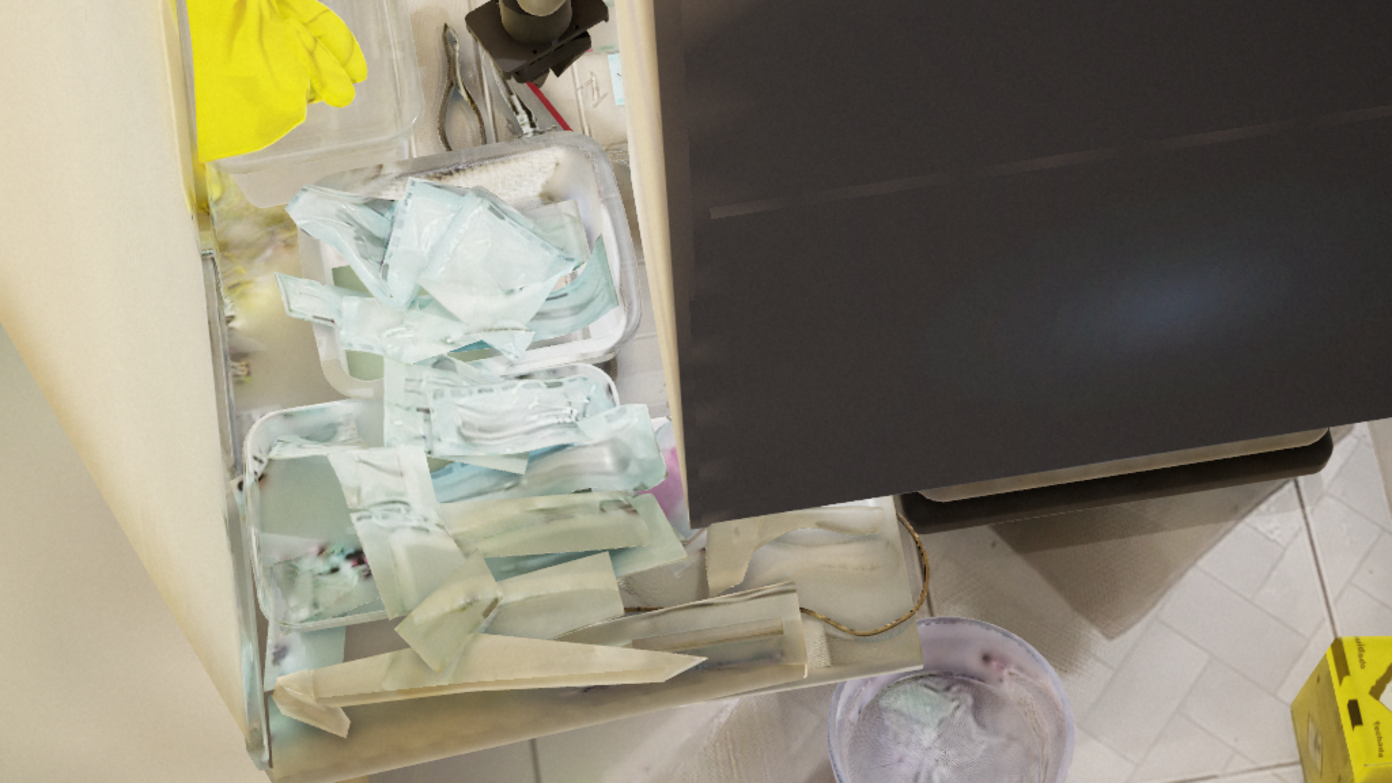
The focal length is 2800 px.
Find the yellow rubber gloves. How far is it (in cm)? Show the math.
Position in the image: (298, 60)
Edge pixels: (194, 81), (367, 68)
Span in the image = √((367 - 194)² + (81 - 68)²) = 173 px
Real span ≈ 13.6 cm
Distance = focal length × real span / span in the image = 2800 × 13.6 / 173 = 220.1 cm
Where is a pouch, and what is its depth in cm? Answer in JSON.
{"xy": [556, 321], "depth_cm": 225.2}
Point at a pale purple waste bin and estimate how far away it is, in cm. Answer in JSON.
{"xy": [1040, 696], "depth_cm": 292.2}
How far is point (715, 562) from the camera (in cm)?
218.4
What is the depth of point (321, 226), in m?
2.210
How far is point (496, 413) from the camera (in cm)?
215.4
